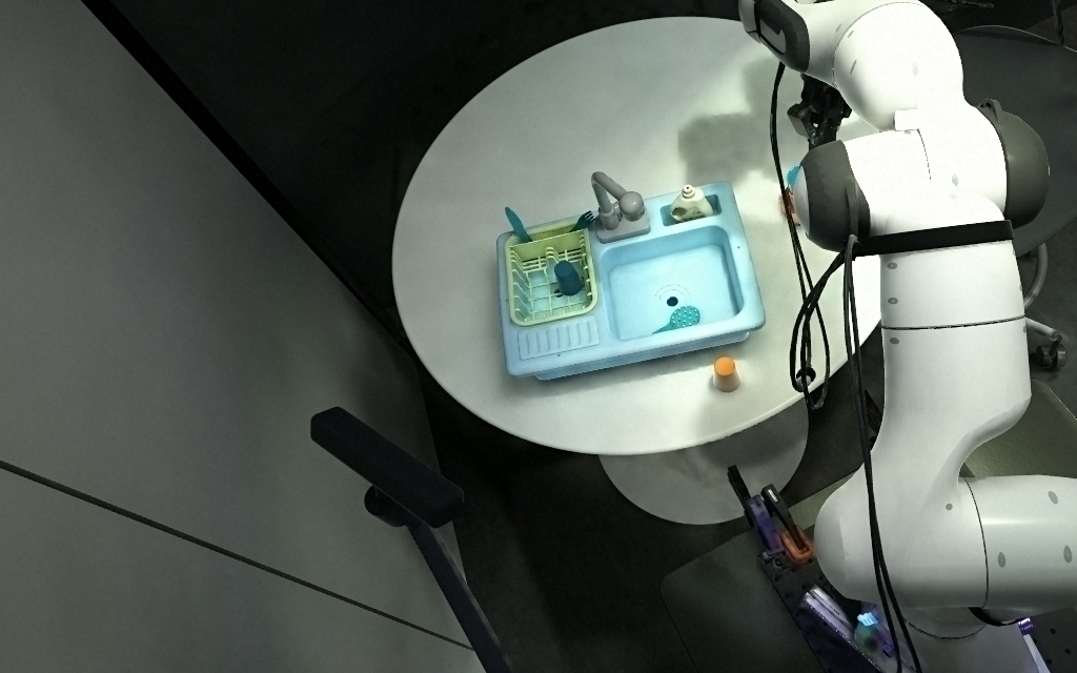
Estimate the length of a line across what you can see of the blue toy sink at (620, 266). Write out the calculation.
True span ≈ 27.2 cm
Opposite edges: (601, 171), (638, 355)
Span in the image = √((638 - 601)² + (355 - 171)²) = 188 px
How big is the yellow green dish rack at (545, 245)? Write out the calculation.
True span ≈ 14.3 cm
Opposite edges: (507, 279), (594, 266)
Span in the image = √((594 - 507)² + (279 - 266)²) = 88 px
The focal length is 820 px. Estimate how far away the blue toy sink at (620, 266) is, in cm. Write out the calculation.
Distance = focal length · true span / span in the image = 820 · 27.2 / 188 = 118.6 cm
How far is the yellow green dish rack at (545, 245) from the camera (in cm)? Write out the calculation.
Distance = focal length · true span / span in the image = 820 · 14.3 / 88 = 133.2 cm
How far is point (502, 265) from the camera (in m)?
1.341
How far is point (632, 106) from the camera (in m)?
1.551
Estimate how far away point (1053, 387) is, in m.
2.143
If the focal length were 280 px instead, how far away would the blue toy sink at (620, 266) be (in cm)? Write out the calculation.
Distance = focal length · true span / span in the image = 280 · 27.2 / 188 = 40.5 cm
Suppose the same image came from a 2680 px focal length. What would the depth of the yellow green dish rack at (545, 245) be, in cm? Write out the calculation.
Distance = focal length · true span / span in the image = 2680 · 14.3 / 88 = 435.5 cm
